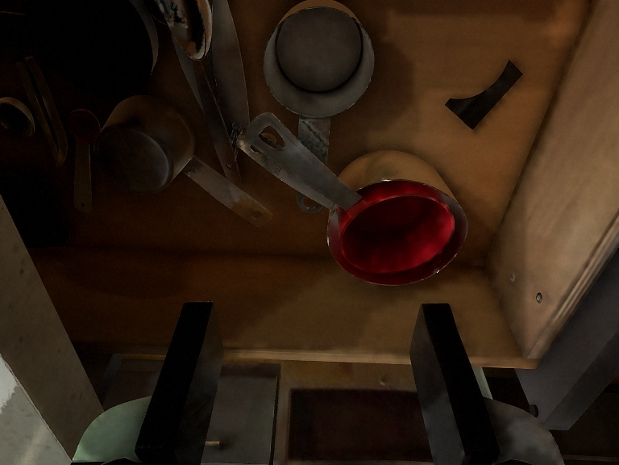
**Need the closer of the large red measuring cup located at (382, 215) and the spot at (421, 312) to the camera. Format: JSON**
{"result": "spot at (421, 312)"}

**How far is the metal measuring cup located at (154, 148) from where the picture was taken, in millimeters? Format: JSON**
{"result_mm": 240}

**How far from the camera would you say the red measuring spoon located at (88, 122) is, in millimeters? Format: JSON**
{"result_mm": 268}

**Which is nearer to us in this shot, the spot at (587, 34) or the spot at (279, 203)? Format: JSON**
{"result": "spot at (587, 34)"}

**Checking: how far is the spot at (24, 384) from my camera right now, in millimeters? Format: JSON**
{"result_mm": 179}

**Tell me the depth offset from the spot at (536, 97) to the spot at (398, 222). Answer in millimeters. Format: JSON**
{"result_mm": 52}

